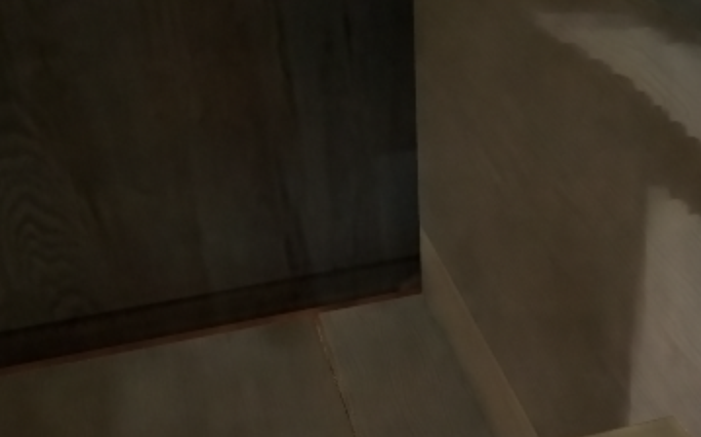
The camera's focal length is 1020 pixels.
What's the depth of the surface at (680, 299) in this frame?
Estimated at 43.9 cm.
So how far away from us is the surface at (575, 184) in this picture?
I'd estimate 53.7 cm.
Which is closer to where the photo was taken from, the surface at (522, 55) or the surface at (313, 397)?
It looks like the surface at (522, 55) is nearer.
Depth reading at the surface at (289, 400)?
It's 84.1 cm away.
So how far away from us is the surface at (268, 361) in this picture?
Maybe 88.6 cm.
